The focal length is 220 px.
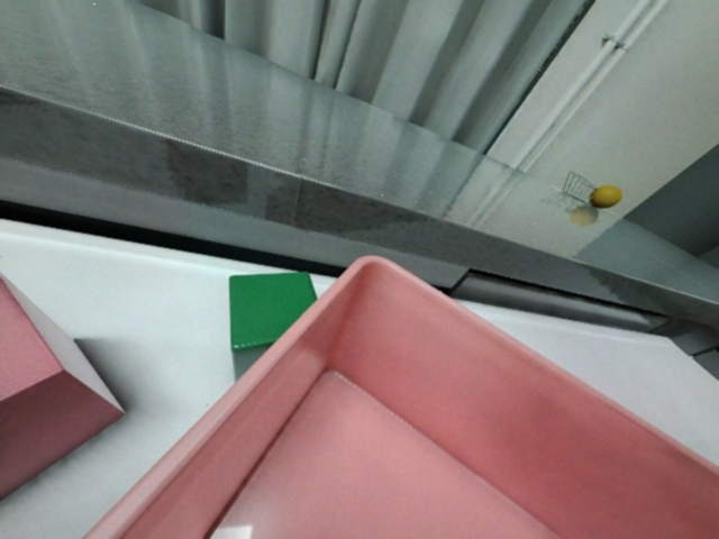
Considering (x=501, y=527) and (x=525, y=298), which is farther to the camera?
(x=525, y=298)

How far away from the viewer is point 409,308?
0.107 metres

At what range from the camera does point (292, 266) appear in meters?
0.246

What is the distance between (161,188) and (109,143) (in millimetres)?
29

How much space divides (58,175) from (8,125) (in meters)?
0.043

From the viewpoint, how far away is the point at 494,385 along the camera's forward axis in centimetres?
10.6

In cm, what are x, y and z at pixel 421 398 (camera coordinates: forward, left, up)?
(13.2, -3.7, -7.6)

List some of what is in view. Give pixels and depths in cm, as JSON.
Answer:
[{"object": "yellow melon", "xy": [611, 198], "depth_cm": 72.1}]

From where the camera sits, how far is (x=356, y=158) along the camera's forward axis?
21.9 centimetres

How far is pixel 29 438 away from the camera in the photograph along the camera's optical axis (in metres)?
0.078

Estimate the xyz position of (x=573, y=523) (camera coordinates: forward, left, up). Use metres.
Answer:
(0.122, -0.118, -0.140)

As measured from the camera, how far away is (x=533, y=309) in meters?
0.331

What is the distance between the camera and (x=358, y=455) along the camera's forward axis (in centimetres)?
12.8

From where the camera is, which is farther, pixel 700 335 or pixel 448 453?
pixel 700 335

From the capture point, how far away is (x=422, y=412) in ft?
0.450

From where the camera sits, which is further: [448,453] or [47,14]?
[47,14]

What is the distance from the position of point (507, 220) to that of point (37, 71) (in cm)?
37.5

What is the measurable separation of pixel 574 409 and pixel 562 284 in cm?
22.2
